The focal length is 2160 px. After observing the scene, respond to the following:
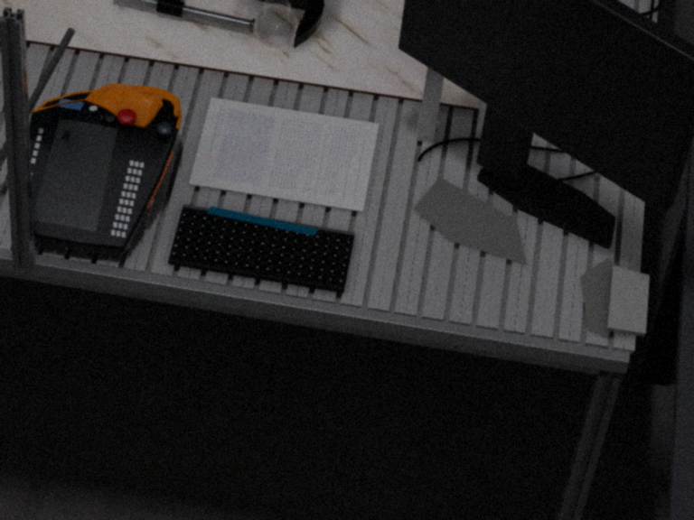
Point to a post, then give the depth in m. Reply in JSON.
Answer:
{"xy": [428, 116], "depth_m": 3.703}

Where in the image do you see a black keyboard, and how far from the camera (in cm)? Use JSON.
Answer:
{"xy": [256, 258], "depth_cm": 352.2}

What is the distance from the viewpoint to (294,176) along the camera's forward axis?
144.32 inches

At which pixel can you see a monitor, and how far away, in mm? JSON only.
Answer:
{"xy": [547, 71], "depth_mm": 3389}

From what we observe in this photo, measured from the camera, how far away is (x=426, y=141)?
3.748m

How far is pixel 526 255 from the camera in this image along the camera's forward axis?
3.598 meters

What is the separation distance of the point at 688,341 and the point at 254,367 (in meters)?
1.111

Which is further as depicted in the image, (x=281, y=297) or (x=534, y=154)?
(x=534, y=154)

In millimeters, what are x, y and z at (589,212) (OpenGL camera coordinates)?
(411, 80, -3662)

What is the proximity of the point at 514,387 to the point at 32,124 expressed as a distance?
49.50 inches

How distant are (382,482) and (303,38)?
89.4 cm

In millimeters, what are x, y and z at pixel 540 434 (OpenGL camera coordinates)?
(384, -346, -4278)

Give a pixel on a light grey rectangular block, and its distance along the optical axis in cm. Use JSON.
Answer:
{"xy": [624, 319], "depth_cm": 351.0}

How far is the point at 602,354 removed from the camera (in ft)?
11.390

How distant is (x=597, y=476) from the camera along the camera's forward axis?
4224 mm

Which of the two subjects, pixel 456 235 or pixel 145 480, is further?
pixel 145 480

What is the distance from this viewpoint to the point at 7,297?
172.99 inches

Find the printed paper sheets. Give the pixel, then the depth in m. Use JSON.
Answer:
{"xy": [302, 171], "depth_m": 3.674}

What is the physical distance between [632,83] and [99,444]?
1422mm

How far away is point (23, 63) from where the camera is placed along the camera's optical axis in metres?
3.137

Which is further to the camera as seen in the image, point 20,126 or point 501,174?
point 501,174

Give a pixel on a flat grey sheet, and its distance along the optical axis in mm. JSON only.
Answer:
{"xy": [456, 218], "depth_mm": 3636}

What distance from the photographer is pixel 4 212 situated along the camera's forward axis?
356.4cm
